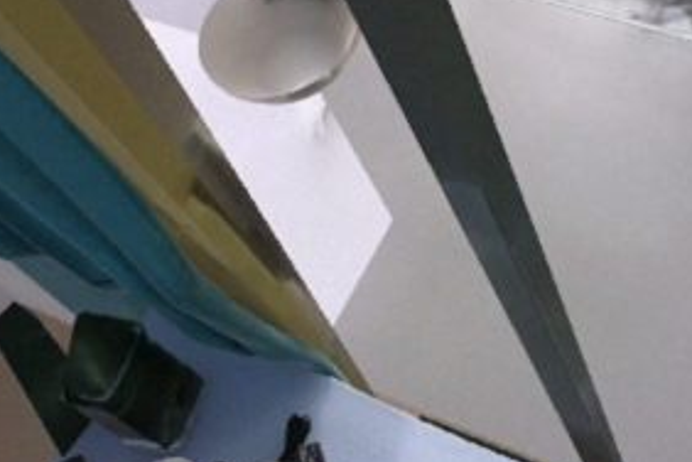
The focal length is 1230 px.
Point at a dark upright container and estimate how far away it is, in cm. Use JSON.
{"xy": [101, 347], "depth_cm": 187.4}
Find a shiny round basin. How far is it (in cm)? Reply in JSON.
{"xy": [290, 47], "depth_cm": 259.9}
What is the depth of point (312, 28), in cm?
261.5
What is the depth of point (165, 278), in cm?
159.0
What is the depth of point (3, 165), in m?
1.375
